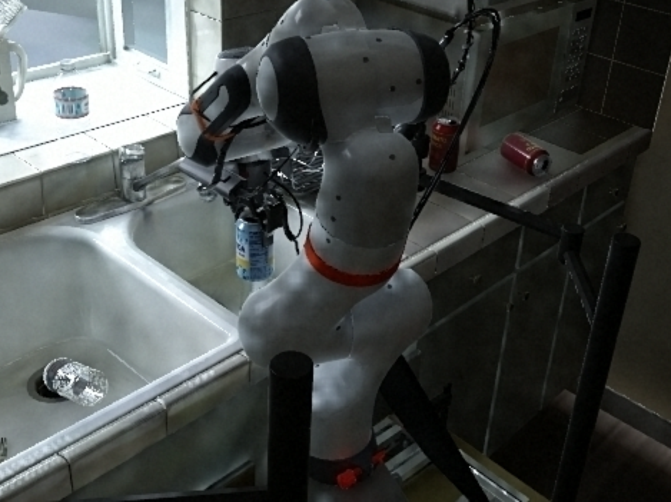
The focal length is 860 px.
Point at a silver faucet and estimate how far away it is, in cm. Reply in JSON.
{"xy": [113, 203], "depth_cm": 168.3}
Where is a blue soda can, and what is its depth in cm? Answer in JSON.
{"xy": [251, 251], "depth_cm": 149.2}
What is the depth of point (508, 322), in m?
2.045
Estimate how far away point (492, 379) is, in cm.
209.7
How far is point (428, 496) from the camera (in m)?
1.356
